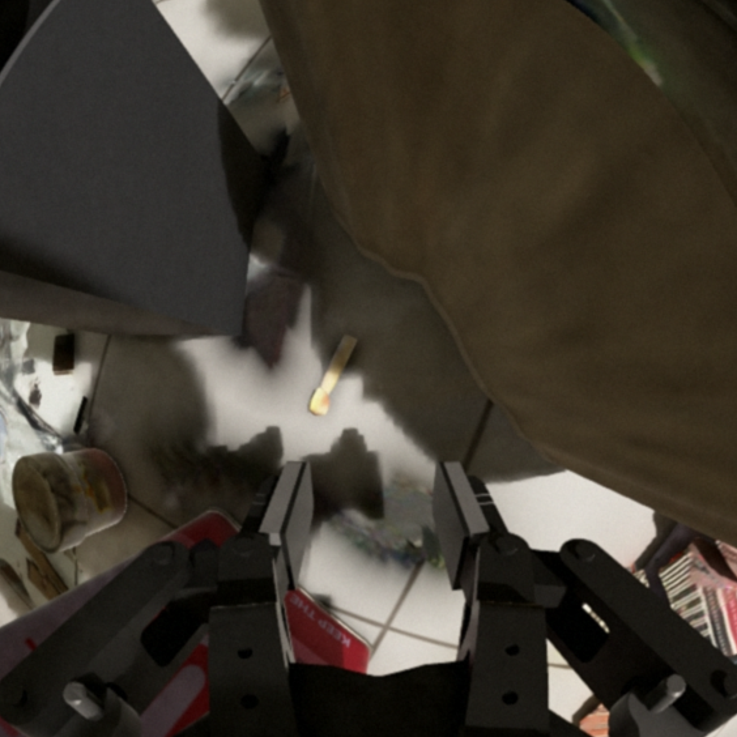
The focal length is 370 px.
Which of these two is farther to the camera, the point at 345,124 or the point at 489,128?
the point at 345,124

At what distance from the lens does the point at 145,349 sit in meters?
0.26

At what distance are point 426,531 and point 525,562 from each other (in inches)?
6.88

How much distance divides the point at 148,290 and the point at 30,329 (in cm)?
30.5

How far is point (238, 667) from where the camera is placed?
39 mm

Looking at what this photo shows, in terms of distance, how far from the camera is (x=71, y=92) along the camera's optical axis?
0.07 m

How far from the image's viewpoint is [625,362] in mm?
70

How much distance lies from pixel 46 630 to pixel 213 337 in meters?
0.21

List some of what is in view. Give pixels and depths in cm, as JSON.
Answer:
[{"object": "glue spreader", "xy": [327, 384], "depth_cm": 23.0}, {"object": "dirty jar", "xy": [96, 485], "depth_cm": 22.2}, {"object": "dark brown block", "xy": [62, 349], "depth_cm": 26.8}]

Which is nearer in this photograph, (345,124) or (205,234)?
(345,124)

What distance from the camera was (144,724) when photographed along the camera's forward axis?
72mm

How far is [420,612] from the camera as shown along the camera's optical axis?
0.22 m

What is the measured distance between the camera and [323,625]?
0.690 feet

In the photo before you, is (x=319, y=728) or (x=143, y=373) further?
(x=143, y=373)

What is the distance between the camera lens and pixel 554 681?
0.21 metres

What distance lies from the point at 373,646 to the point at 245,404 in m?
0.21

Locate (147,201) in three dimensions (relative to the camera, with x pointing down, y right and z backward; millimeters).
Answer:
(-75, -98, -132)

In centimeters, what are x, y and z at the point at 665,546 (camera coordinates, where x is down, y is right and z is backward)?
(13.8, 23.3, -19.6)
